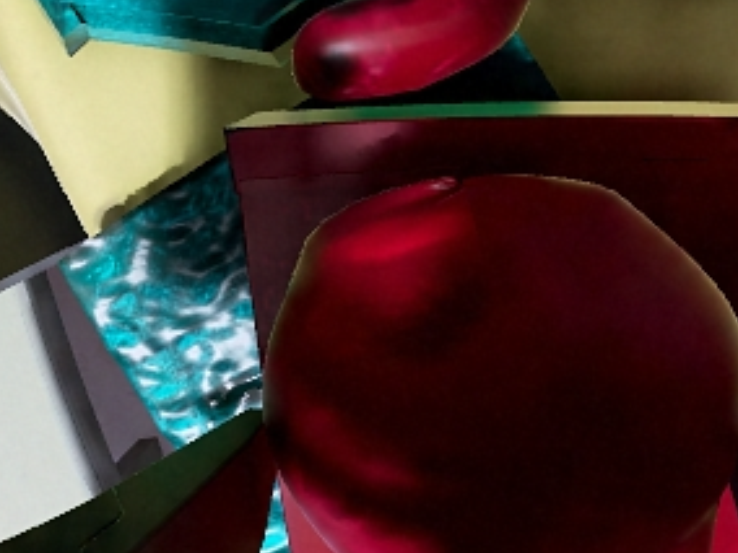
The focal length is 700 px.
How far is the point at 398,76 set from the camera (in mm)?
120

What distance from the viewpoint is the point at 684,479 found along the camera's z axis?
77mm

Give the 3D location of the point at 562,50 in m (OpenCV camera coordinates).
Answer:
(0.045, -0.053, 0.154)

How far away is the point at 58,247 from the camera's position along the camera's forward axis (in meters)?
0.30

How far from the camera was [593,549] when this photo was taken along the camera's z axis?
0.257ft

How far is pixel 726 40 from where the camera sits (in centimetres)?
14.9

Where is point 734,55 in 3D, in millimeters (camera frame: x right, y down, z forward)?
(90, -54, 150)

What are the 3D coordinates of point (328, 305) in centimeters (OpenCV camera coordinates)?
(-0.5, 0.4, 8.9)

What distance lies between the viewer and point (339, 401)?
8.4 centimetres

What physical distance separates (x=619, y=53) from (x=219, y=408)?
127 mm

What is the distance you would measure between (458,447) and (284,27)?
107mm

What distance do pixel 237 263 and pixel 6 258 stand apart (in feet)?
0.54

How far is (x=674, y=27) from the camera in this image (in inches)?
5.91

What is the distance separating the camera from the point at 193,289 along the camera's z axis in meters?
0.15

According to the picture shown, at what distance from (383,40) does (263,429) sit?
0.219ft

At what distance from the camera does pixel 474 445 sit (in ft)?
0.26
